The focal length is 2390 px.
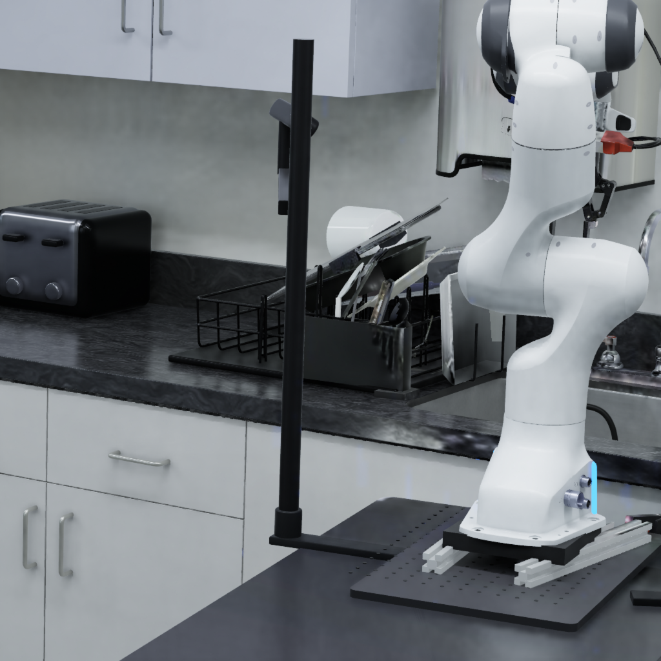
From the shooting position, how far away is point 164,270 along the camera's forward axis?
15.103ft

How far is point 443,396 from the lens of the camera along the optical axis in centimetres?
392.2

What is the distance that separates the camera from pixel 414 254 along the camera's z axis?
12.972ft

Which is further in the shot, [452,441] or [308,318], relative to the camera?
[308,318]

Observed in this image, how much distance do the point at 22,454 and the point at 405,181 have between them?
2.798 ft

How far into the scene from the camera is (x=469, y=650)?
2.874 metres

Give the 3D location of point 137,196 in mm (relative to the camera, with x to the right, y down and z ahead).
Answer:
(-373, -259, 4634)

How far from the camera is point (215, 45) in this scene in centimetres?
410.5

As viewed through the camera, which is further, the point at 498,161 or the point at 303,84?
the point at 498,161

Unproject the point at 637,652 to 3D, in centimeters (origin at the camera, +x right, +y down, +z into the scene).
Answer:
(37.0, 38.9, 288.6)

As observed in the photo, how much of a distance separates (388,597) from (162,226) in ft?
5.598

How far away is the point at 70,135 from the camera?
15.408ft

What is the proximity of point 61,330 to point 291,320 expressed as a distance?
3.818 feet

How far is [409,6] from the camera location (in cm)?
413.4

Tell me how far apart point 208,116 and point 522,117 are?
1.506m

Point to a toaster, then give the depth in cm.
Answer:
(69, 274), 441.2 cm

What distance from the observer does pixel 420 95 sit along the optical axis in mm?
4285

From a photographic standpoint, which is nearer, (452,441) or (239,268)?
(452,441)
